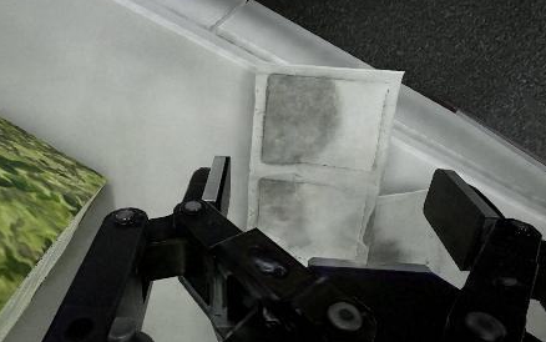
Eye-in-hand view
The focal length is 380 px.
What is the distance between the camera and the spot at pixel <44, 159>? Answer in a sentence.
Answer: It's roughly 20.4 cm from the lens.
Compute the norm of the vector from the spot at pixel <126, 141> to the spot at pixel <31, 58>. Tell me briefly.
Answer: 6.4 cm or so.
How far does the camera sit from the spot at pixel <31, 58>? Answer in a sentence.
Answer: It's about 19.8 cm away.
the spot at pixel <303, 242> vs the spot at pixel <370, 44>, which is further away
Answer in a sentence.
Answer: That would be the spot at pixel <370, 44>.
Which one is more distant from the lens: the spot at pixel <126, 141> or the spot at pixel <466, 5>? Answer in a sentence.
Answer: The spot at pixel <466, 5> is further.
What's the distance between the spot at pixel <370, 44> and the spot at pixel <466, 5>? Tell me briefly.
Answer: 26.0 cm
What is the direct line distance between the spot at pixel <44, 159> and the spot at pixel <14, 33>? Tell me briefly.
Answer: About 6.7 cm, straight-line.
